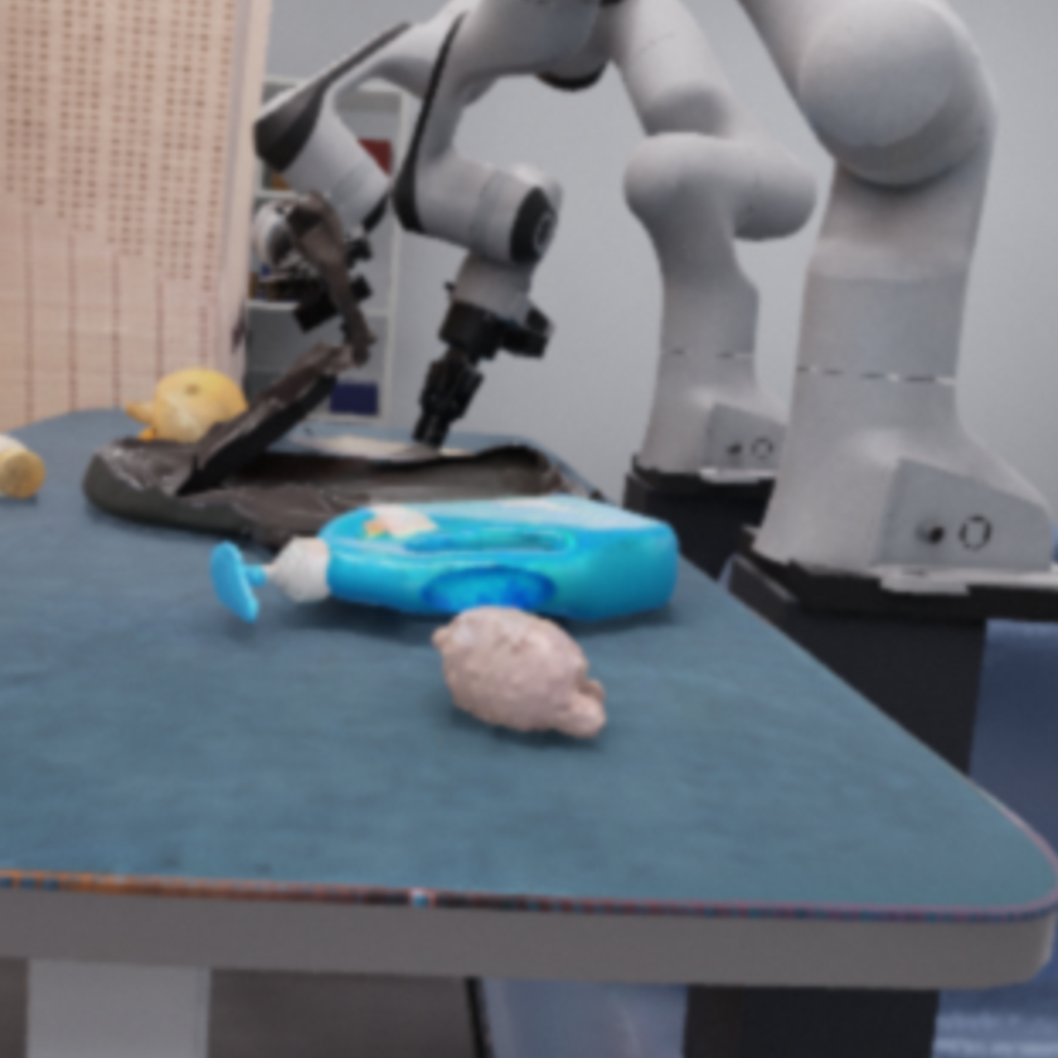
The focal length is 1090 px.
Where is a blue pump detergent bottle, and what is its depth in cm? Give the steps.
Position in the image: (580, 569)
Edge pixels: (329, 557), (676, 557)
Span in the image = 676 - 329 = 347 px
Physical span ~ 21.4 cm
Distance from the camera = focal length * physical span / span in the image = 1090 * 21.4 / 347 = 67.2 cm
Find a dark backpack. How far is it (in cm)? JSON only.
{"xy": [236, 457], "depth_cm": 85.3}
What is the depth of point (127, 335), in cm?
171.2
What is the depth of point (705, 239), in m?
1.221
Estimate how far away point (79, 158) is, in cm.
168.4
